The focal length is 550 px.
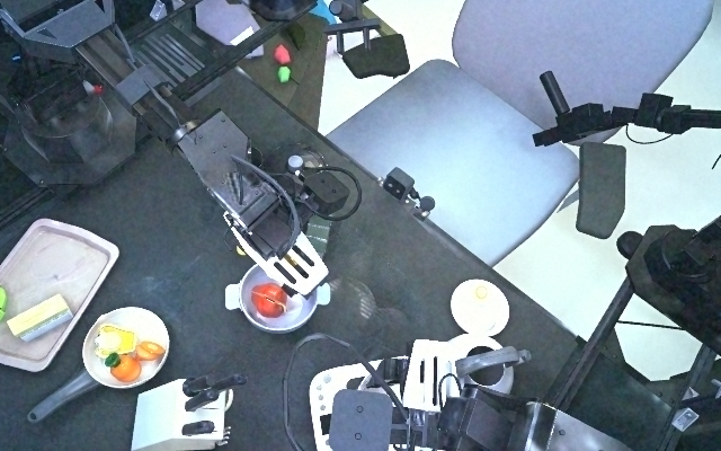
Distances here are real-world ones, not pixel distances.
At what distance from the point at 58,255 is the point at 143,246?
12.8cm

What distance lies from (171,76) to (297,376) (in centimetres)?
62.8

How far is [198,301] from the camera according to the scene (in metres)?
0.862

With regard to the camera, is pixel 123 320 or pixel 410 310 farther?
pixel 410 310

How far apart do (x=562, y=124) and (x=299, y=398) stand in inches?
25.47

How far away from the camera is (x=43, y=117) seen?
836mm

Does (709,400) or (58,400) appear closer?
(58,400)

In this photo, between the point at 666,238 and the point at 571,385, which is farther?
the point at 666,238

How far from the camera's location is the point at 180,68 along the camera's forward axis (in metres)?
1.068

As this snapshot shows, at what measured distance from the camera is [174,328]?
83.8cm

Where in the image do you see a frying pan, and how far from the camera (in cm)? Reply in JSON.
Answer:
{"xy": [89, 374], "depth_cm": 76.6}

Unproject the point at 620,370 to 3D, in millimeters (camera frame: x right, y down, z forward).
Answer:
(432, 241, 907)

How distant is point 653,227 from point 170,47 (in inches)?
39.18

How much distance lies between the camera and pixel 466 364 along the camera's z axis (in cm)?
76.7

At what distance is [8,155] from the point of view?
2.930 feet

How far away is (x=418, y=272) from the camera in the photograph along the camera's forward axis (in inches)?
36.90

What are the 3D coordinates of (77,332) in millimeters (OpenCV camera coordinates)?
(-424, 159, 816)

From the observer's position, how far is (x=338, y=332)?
870mm

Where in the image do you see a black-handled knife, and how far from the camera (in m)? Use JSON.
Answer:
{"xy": [187, 427], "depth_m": 0.644}
